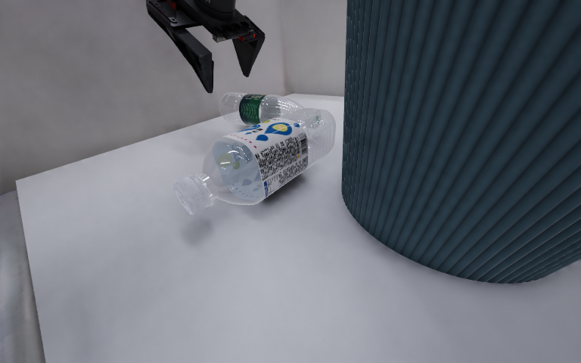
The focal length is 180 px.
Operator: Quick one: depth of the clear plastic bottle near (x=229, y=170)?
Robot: It's about 15cm away.
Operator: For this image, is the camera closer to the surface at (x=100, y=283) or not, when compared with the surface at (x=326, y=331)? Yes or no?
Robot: No.
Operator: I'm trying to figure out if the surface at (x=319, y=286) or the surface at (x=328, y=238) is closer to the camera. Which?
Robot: The closer one is the surface at (x=319, y=286).
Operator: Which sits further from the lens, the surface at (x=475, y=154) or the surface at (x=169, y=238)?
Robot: The surface at (x=169, y=238).
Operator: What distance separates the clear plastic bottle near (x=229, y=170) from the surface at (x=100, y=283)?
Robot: 12cm or so.
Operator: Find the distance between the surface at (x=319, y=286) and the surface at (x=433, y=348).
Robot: Best guess: 6cm.
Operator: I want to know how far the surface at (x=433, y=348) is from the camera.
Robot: The depth is 9cm.
